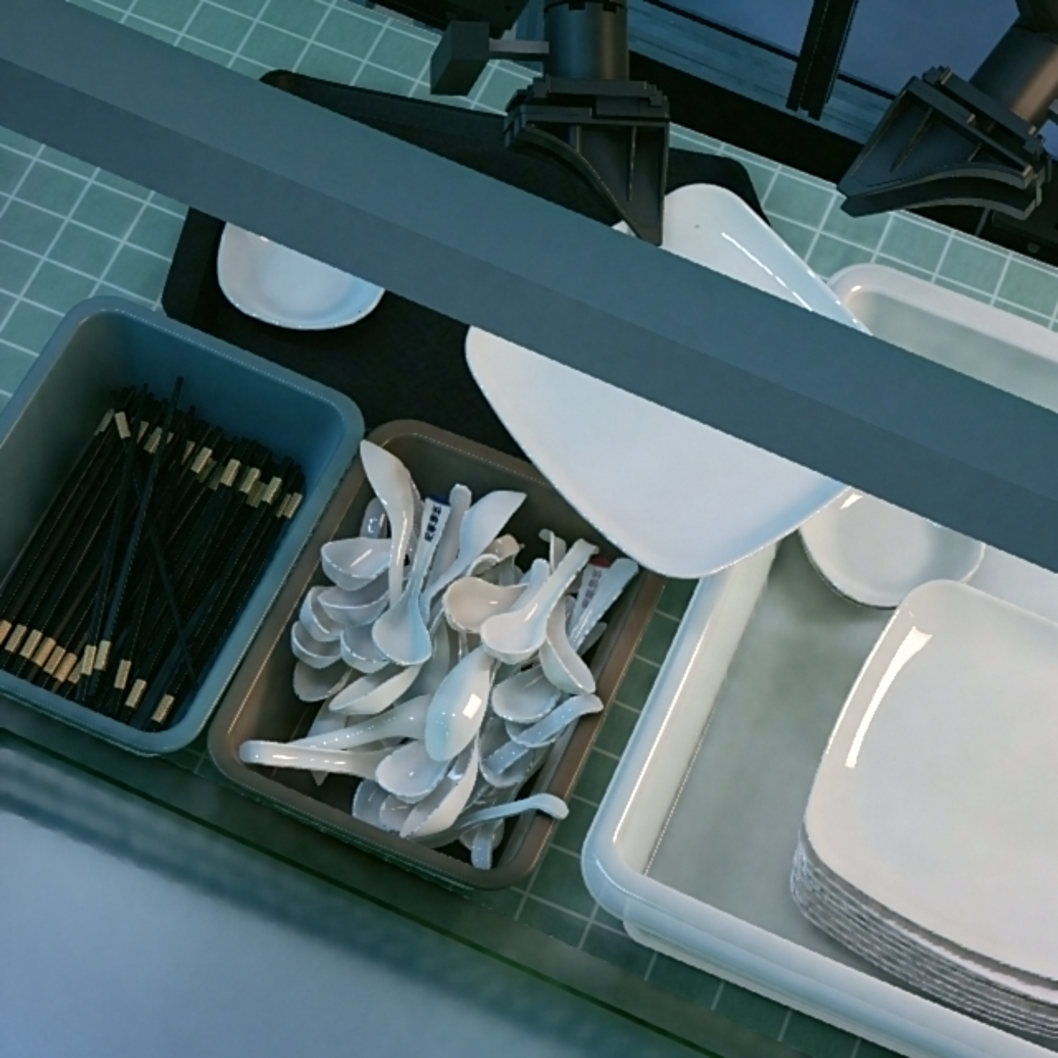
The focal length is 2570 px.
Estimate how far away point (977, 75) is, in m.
1.667
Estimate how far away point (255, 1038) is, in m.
1.658
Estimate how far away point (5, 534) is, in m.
1.780
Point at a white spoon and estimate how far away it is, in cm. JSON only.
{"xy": [379, 460], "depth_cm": 173.3}
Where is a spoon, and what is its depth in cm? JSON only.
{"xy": [465, 686], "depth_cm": 166.9}
